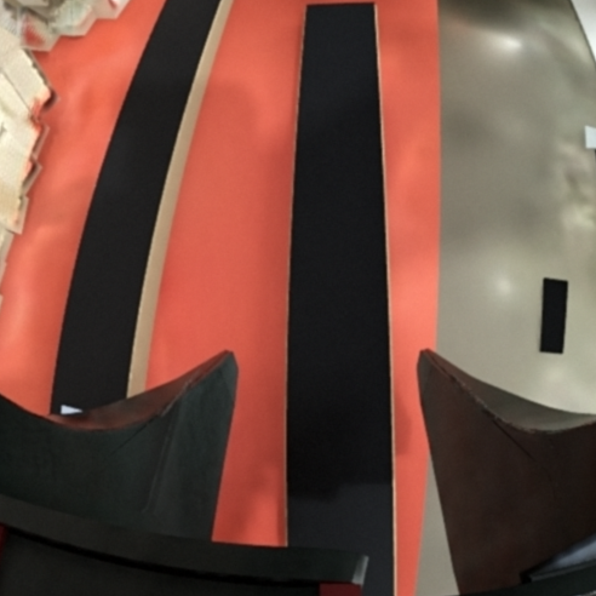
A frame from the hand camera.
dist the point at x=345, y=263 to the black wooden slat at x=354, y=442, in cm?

approx. 6.9 centimeters

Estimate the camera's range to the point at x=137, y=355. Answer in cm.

approx. 19.0 centimeters

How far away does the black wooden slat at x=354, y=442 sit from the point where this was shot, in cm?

approx. 16.6 centimeters

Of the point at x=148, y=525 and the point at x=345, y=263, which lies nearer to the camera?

the point at x=148, y=525

